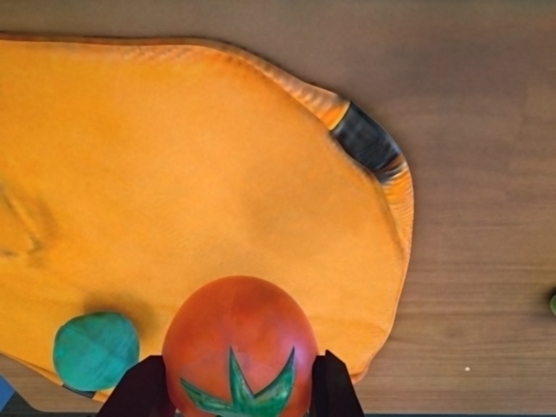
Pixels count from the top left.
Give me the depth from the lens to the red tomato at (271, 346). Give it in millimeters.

Around 94 mm.

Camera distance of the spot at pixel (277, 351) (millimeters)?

94 mm.

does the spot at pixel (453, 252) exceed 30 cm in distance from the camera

no

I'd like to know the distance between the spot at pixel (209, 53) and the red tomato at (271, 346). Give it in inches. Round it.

Close to 5 in.

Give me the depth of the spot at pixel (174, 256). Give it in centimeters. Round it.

It's 19 cm away.

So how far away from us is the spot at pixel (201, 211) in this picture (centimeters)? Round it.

I'd estimate 17 cm.

